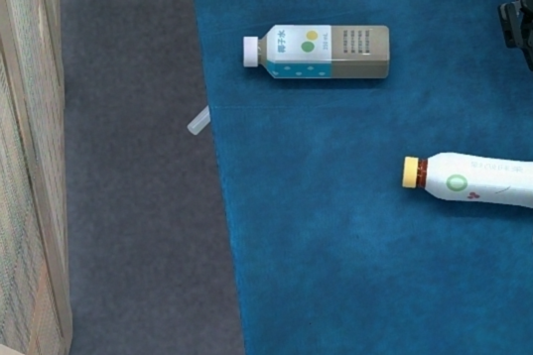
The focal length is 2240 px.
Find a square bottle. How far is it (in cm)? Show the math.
Pixel: (321, 47)
Edge pixels: (258, 51), (388, 51)
Size in pixels = 388 - 258 = 130 px
Actual size ≈ 17.6 cm
Depth = focal length * actual size / size in pixels = 2240 * 17.6 / 130 = 303.3 cm
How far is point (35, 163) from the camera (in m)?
3.06
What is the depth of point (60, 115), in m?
3.73
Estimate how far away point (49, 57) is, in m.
3.55
